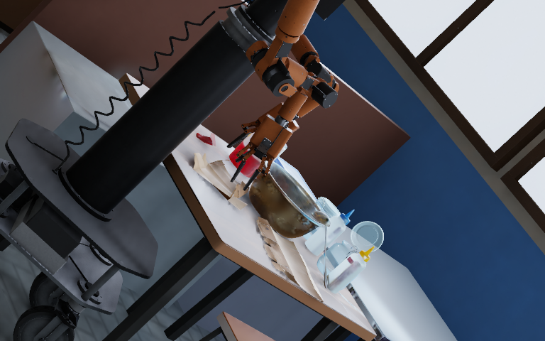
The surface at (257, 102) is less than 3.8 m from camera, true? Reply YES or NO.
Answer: NO.
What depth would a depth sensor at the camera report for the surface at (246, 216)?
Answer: Maybe 4.16 m.
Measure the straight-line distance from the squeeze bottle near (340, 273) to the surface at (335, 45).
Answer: It comes to 2.09 m.
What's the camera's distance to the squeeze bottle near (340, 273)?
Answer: Depth: 4.25 m.
